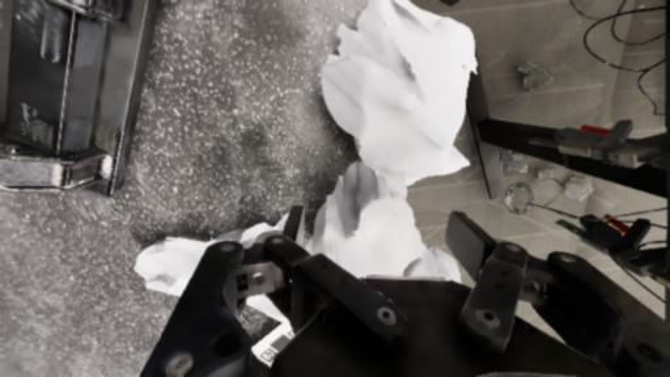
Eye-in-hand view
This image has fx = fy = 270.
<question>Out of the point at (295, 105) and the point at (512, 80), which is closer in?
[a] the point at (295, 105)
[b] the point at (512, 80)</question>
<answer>a</answer>
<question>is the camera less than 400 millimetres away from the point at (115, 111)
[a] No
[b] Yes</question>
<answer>b</answer>
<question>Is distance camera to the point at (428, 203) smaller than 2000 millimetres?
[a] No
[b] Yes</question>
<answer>b</answer>
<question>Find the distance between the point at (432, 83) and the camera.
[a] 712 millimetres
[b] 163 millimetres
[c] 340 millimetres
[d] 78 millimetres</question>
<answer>b</answer>
